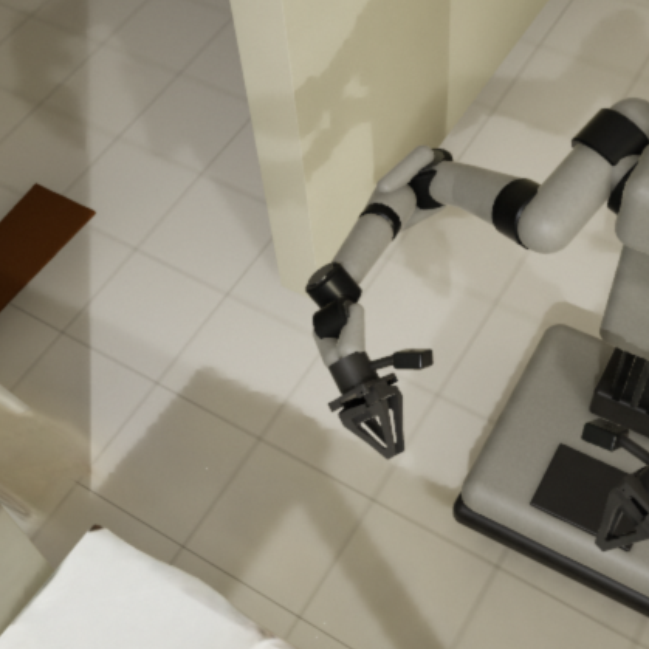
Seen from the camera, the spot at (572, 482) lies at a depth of 1.95 m.
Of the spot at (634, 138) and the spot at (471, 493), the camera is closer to the spot at (634, 138).
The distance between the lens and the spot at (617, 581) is 1.93 m.
